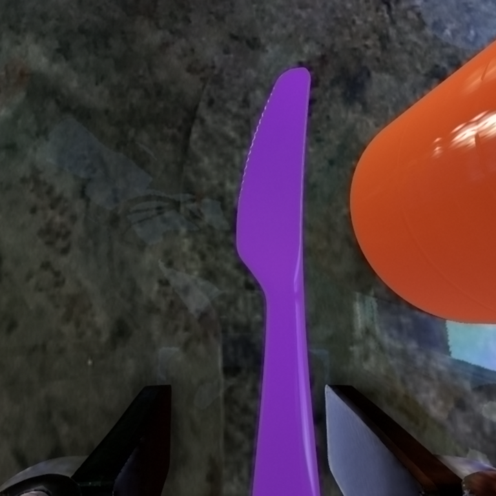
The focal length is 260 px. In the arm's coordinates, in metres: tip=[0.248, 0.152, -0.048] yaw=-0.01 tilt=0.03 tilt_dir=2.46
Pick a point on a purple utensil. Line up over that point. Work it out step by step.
Purple utensil: pixel (264, 225)
Going straight down, the gripper lands at: (245, 408)
Gap right in the image ~ 0.006 m
Gap up in the image ~ 0.057 m
Image right, in the arm's axes = (cos(yaw), sin(yaw)) = (cos(-0.01), sin(-0.01)) = (1.000, -0.010)
Image up, in the arm's axes = (-sin(yaw), cos(yaw)) = (0.010, 1.000)
Move = gap right * image right + gap up * image up = 0.006 * (1.000, -0.010) + 0.057 * (0.010, 1.000) = (0.007, 0.057) m
Goal = tip + move = (0.248, 0.152) + (0.007, 0.057) = (0.255, 0.209) m
Distance to move = sqrt(0.007**2 + 0.057**2) = 0.057 m
Lined up already (within 0.02 m)? 0.057 >= 0.02, so no
